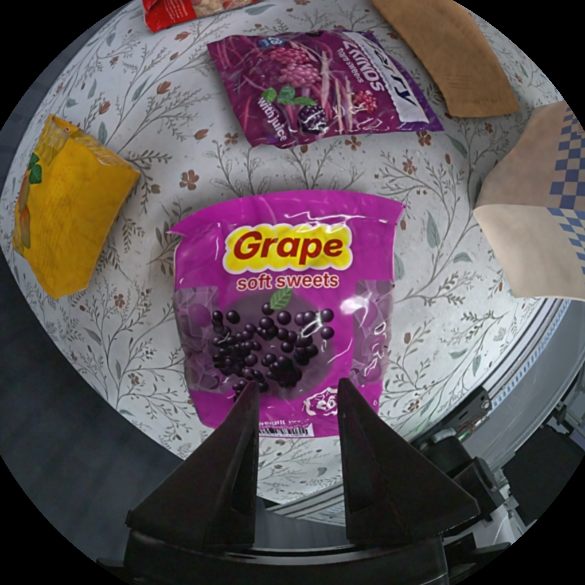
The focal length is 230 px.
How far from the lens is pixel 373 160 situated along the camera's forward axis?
15.1cm

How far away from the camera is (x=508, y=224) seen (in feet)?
0.476

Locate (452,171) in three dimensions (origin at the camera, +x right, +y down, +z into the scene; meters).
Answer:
(0.143, -0.108, 0.151)

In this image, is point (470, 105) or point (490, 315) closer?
point (470, 105)

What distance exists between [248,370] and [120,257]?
0.503ft

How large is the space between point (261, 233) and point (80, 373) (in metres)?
0.306

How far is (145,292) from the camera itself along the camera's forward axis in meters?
0.174

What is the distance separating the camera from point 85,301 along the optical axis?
6.84 inches

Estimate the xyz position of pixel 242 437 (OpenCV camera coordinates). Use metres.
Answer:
(-0.016, 0.046, 0.062)

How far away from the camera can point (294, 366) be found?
12.5cm

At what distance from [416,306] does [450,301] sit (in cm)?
4.1

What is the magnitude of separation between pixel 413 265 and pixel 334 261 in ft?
0.313

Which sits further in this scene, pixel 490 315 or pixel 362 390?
pixel 490 315

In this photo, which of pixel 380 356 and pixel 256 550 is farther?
pixel 380 356

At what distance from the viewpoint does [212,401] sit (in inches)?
5.22

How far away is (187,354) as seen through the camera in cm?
12.5

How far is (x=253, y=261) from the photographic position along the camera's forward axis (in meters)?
0.118
